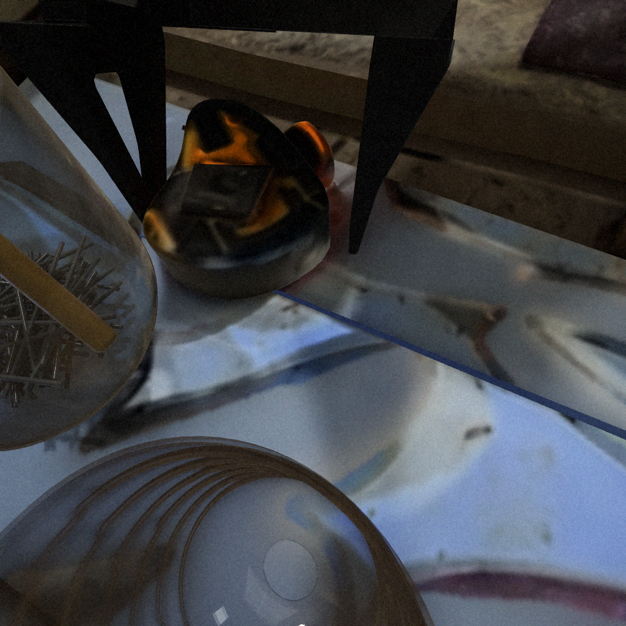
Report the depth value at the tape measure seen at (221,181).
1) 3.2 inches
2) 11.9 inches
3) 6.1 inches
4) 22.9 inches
3) 6.1 inches
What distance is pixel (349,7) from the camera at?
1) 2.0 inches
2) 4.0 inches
2) 4.0 inches
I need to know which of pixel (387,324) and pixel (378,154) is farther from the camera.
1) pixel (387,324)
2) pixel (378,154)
1) pixel (387,324)
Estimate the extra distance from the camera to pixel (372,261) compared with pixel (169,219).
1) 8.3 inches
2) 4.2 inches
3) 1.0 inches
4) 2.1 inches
3) 1.0 inches
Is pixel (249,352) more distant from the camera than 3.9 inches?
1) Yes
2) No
1) Yes
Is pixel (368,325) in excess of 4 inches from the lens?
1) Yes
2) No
1) Yes
